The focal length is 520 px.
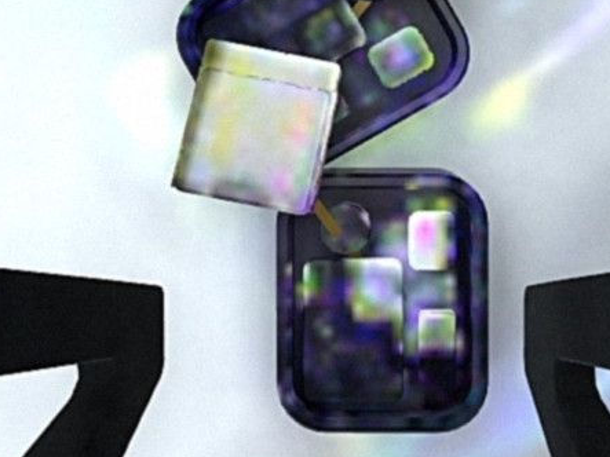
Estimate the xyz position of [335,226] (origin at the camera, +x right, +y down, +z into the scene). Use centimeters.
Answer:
(0.7, -0.1, 9.9)

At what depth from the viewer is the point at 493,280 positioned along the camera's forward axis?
0.357 feet

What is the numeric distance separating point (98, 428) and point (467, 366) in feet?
0.207

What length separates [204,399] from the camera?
0.124 metres

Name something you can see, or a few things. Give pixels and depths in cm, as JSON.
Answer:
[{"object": "dark electronic module", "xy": [400, 362], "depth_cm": 10.3}]

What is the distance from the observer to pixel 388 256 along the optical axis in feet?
0.332

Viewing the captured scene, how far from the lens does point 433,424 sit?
0.104 m

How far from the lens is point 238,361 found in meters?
0.121

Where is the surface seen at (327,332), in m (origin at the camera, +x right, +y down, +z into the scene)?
(0.006, 0.018, 0.104)

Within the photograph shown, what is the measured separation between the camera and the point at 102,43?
11.1 centimetres

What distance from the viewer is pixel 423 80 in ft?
0.304

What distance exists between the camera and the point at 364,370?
0.105 meters
